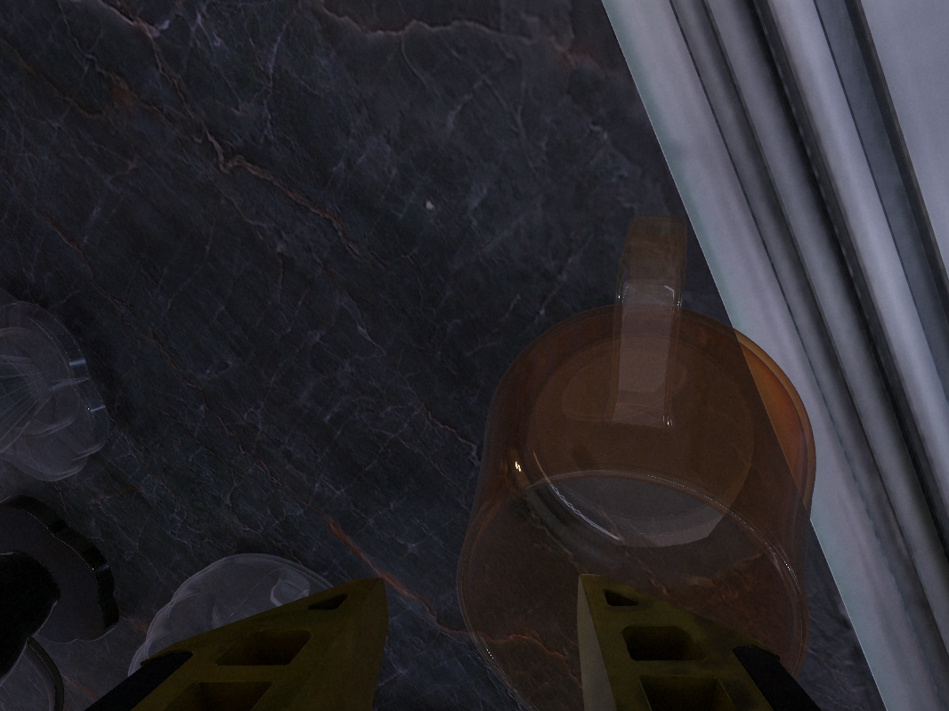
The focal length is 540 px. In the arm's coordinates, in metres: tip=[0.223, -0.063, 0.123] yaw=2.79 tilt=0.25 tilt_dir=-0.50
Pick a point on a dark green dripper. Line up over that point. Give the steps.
Dark green dripper: pixel (14, 589)
Where the gripper would land: (564, 410)
Offset right in the image ~ -0.269 m
Offset up in the image ~ -0.117 m
Image right, in the arm's axes = (cos(yaw), sin(yaw)) = (cos(2.79), sin(2.79)) = (-0.939, 0.344)
Image up, in the arm's axes = (-sin(yaw), cos(yaw)) = (-0.344, -0.939)
Move = offset right * image right + offset up * image up = -0.269 * (-0.939, 0.344) + (-0.117) * (-0.344, -0.939) = (0.293, 0.017) m
Target = tip + move = (0.223, -0.063) + (0.293, 0.017) = (0.516, -0.046) m
Length of the move = sqrt(0.293**2 + 0.017**2) = 0.293 m
Lined up before the move (within 0.02 m)? 0.293 >= 0.02, so no
